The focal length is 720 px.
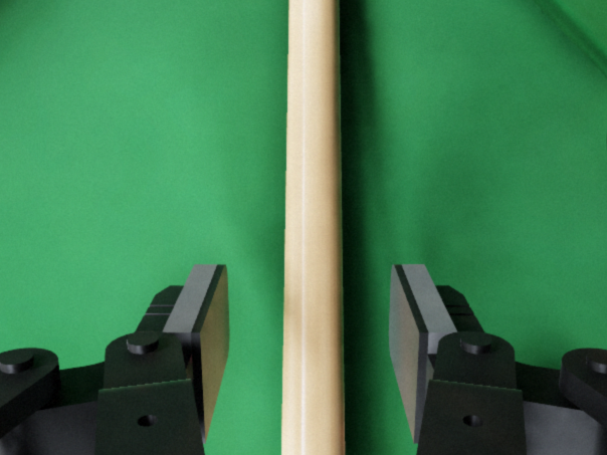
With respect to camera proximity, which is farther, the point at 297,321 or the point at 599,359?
the point at 297,321

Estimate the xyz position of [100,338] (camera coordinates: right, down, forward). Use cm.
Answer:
(-5.1, 2.8, 18.3)

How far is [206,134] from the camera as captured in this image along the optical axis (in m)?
0.180

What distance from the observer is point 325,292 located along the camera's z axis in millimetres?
162

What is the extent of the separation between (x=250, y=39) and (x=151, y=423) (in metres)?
0.114

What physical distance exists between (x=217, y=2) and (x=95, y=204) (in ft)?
0.192

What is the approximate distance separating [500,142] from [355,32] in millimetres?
45

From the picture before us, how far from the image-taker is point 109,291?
0.599ft

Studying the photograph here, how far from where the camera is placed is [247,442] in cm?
18.5

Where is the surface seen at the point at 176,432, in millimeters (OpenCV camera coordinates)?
(-15, 24, 85)

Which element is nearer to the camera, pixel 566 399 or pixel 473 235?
pixel 566 399

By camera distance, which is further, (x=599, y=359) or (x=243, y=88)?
(x=243, y=88)

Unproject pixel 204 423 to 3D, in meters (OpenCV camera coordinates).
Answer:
(-0.018, 0.035, 0.130)

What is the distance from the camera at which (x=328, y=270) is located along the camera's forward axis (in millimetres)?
163

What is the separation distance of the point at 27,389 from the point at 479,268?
0.377 ft

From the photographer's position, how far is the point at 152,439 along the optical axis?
8.4cm

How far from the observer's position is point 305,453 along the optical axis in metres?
0.161

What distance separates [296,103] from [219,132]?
0.084ft

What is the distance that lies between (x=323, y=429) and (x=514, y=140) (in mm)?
84

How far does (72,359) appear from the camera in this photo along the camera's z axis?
7.23 inches

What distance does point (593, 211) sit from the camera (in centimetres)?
18.1
